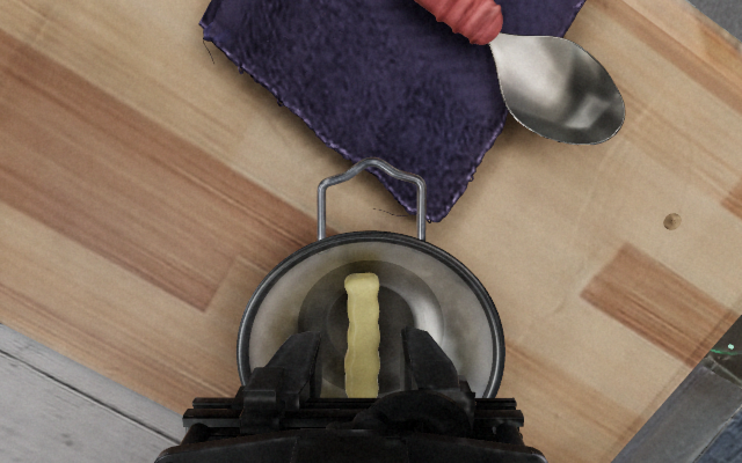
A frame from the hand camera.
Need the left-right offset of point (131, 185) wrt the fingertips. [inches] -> Close to 3.6 inches left.
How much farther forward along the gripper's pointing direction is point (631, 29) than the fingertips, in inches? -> Point (631, 29): 0.5 inches.
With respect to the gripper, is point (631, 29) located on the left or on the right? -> Right, I think.
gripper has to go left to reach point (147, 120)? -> yes
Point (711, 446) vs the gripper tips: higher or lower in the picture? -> Point (711, 446) is lower in the picture.
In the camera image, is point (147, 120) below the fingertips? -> No.
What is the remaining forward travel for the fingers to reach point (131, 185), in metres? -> Close to 0.015 metres.
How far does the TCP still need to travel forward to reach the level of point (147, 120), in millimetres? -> 14 millimetres.
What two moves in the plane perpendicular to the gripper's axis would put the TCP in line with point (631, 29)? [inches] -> Shift 3.9 inches right and 4.8 inches up.
